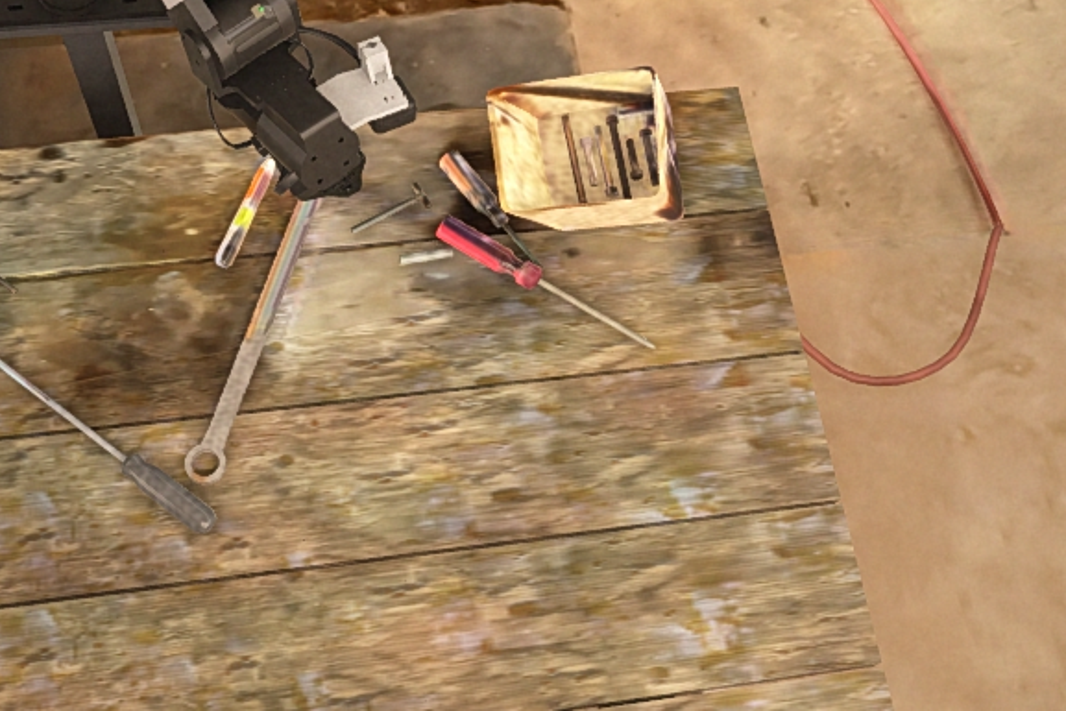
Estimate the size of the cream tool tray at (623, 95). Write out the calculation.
Actual span ≈ 14.8 cm
Opposite edges: (574, 75), (595, 226)
Apparent span = √((595 - 574)² + (226 - 75)²) = 152 px
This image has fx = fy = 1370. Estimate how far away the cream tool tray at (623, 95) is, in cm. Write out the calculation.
Depth = focal length · actual span / apparent span = 1370 · 14.8 / 152 = 133.4 cm
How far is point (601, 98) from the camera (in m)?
1.360
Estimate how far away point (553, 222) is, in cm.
129.2
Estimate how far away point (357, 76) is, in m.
1.165
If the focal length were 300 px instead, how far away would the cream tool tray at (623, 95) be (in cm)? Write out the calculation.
Depth = focal length · actual span / apparent span = 300 · 14.8 / 152 = 29.2 cm
